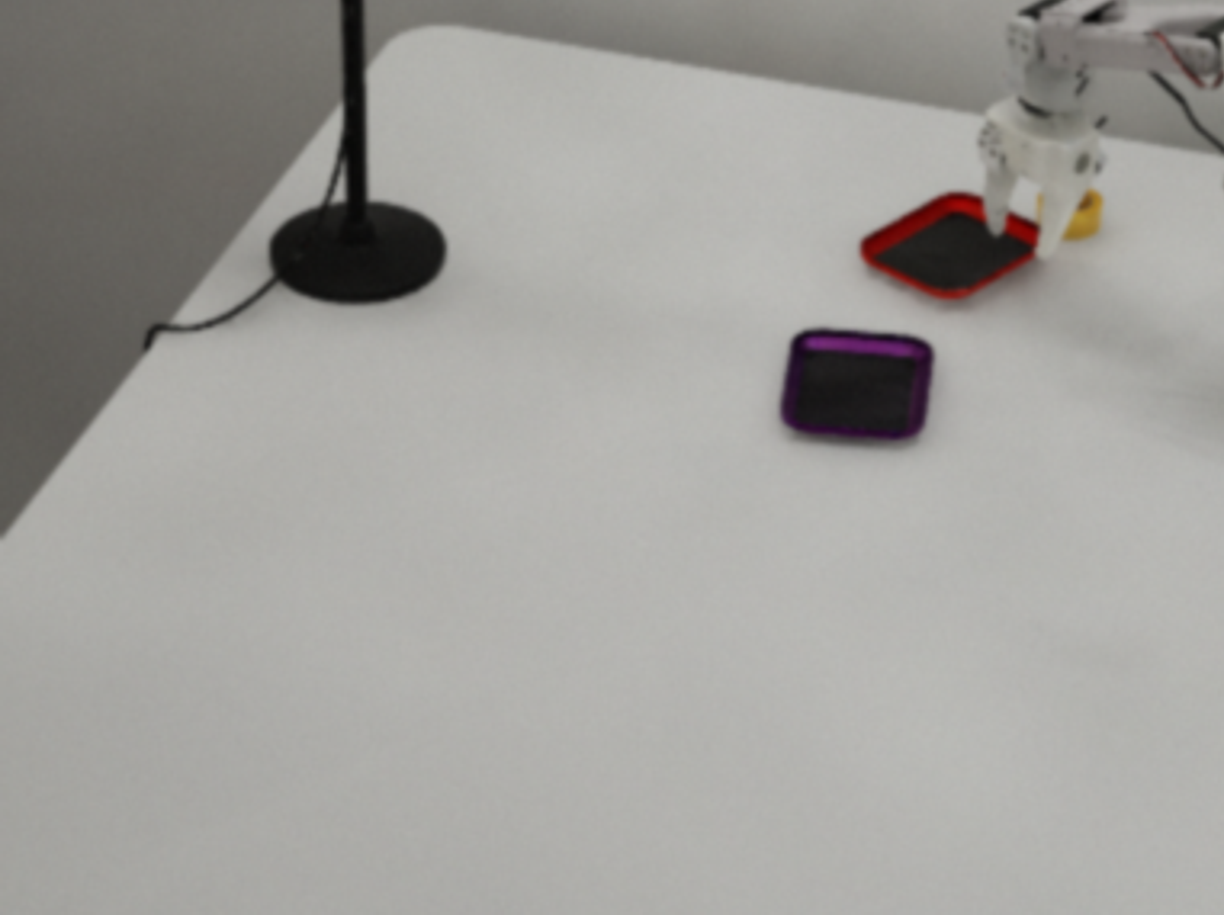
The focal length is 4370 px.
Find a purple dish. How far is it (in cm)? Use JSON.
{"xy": [878, 374], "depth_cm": 266.2}
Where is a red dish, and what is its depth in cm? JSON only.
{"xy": [936, 239], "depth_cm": 280.2}
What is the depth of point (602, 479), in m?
2.553
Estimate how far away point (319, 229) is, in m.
2.746
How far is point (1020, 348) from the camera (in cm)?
270.1
